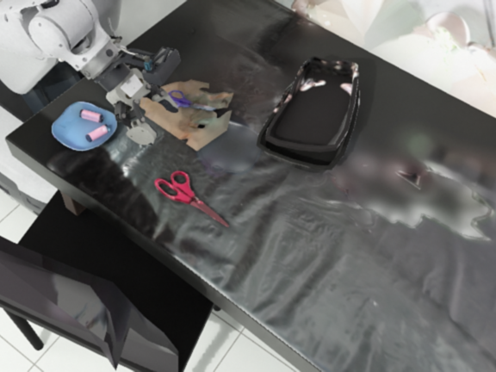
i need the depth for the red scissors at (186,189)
108.0 cm.
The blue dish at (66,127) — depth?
115.4 cm.
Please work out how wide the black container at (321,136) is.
18.3 cm.
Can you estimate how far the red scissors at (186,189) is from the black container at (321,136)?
30.3 cm.
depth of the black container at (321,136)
110.1 cm.
